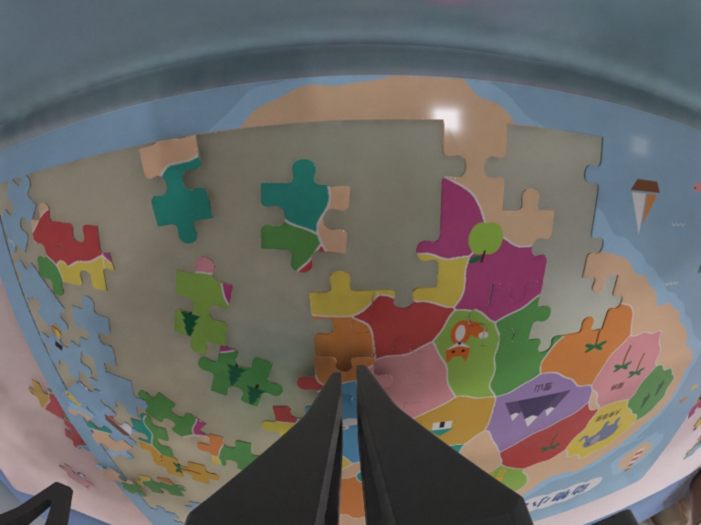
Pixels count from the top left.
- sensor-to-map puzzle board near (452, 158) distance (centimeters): 9.8
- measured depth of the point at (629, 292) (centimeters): 11.7
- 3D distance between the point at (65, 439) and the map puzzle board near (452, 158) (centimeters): 28.9
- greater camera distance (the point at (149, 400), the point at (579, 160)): point at (149, 400)
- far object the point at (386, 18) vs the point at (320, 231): point at (320, 231)
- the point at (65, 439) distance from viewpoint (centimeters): 16.2
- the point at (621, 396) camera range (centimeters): 14.4
